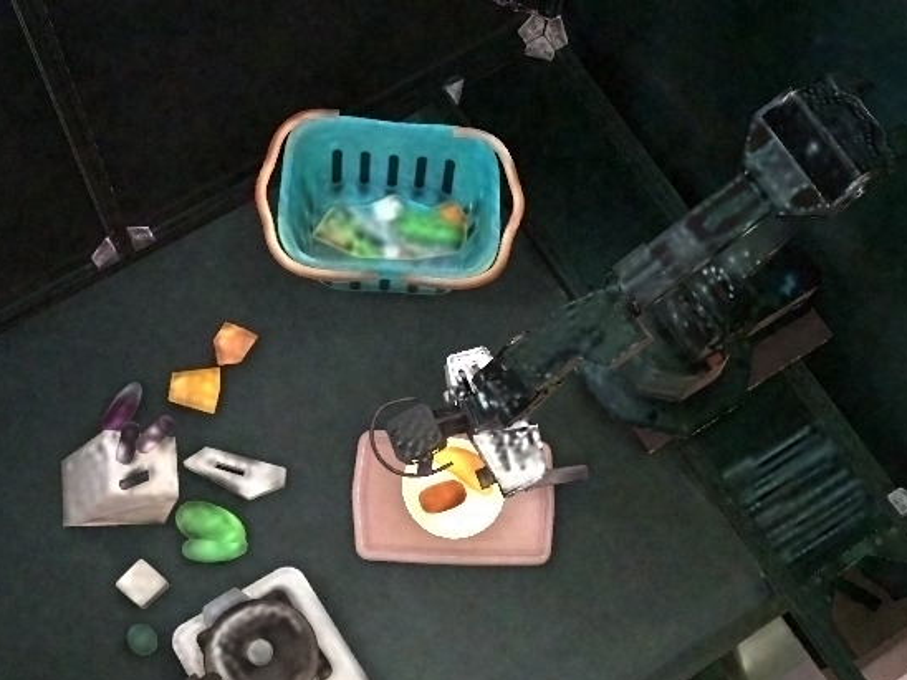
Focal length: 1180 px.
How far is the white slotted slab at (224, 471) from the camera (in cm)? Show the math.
Actual size ≈ 11.4 cm
Opposite edges: (183, 461), (282, 487)
Size in the image = √((282 − 183)² + (487 − 461)²) = 102 px
Distance = focal length × actual size / size in the image = 1180 × 11.4 / 102 = 131.9 cm
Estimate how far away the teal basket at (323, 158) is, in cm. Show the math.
Actual size ≈ 29.6 cm
Opposite edges: (255, 188), (519, 224)
Size in the image = √((519 − 255)² + (224 − 188)²) = 266 px
Distance = focal length × actual size / size in the image = 1180 × 29.6 / 266 = 131.3 cm
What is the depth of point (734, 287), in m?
1.180
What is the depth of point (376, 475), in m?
1.334
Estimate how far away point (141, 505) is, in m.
1.226
